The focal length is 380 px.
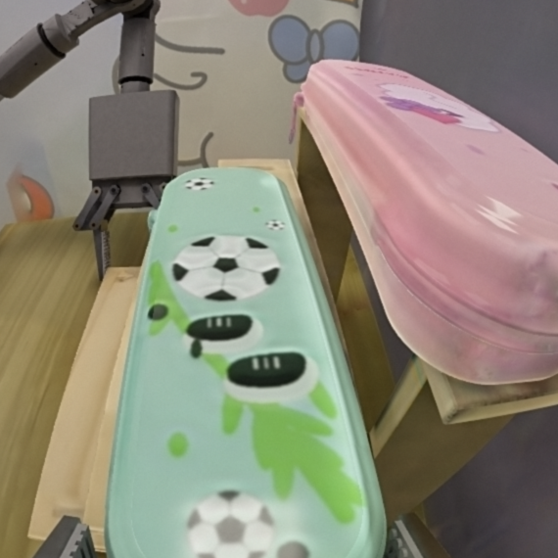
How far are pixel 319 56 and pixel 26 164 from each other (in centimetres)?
50.8

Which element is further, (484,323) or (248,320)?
(248,320)

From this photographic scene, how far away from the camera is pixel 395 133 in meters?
0.10

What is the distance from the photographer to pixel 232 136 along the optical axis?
55.5 cm

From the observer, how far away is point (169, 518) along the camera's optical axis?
69mm

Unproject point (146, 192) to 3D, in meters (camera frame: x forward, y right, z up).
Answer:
(0.373, -0.135, 0.092)

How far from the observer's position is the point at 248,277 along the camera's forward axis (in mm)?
135

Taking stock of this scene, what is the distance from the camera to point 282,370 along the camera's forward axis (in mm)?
105

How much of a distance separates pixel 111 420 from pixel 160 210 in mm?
121

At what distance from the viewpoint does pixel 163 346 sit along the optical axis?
0.354ft

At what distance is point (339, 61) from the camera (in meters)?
0.21

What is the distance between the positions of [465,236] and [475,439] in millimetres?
114

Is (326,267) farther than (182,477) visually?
Yes

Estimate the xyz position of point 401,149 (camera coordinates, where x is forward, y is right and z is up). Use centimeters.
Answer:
(8.9, 3.1, 3.2)

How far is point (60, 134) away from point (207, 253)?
0.55m

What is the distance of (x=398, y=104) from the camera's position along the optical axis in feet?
0.39

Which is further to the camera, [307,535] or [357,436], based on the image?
[357,436]
